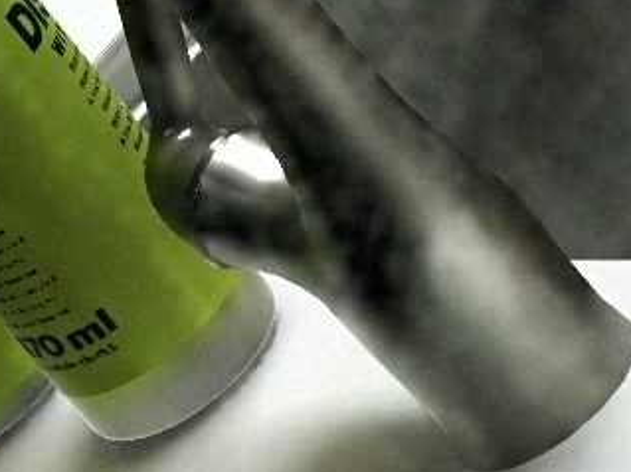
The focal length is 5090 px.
camera to the faucet near column 436, row 228 distance pls
a: 1.20 m
b: 0.72 m
a
What is the distance between the faucet near column 436, row 228 and point column 119, row 180, measured point to point?
a: 0.33 m
b: 0.15 m
c: 0.10 m
d: 0.23 m
b
Point column 359, row 376 is how far from point column 119, row 230?
a: 0.15 m
b: 0.07 m
b
please estimate depth for point column 119, row 230
a: 2.36 m
b: 4.20 m
c: 1.33 m
c
